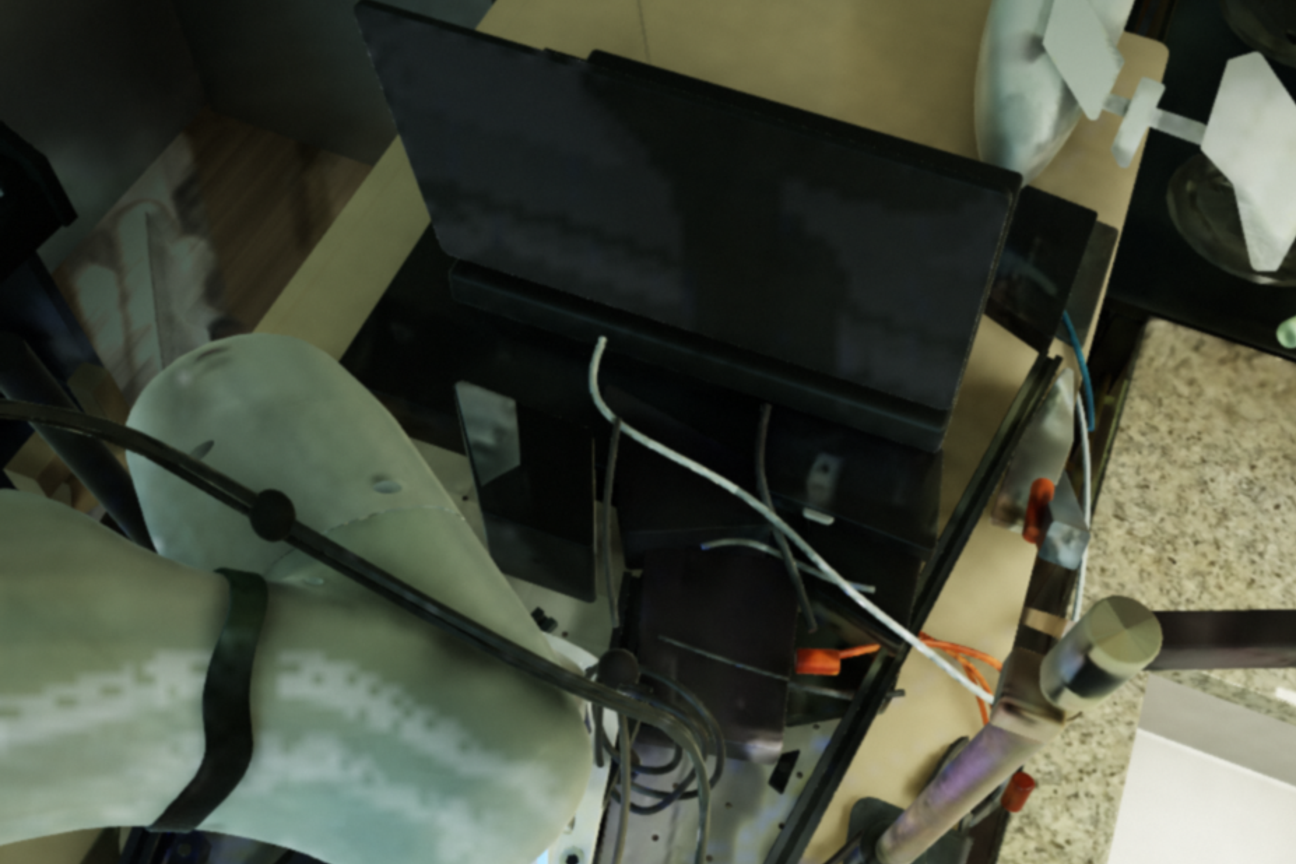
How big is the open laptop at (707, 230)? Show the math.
True size: about 39.9 cm
Edge pixels: (401, 138), (982, 314)
Size in the image = sqrt((982 - 401)^2 + (314 - 138)^2) = 607 px
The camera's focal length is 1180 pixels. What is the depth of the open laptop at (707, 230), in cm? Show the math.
Distance from the camera = focal length * true size / size in the image = 1180 * 39.9 / 607 = 77.6 cm
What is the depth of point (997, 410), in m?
1.035
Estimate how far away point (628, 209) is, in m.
0.768
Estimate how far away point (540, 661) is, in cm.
41.7
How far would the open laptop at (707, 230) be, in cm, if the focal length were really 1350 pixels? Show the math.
Distance from the camera = focal length * true size / size in the image = 1350 * 39.9 / 607 = 88.7 cm
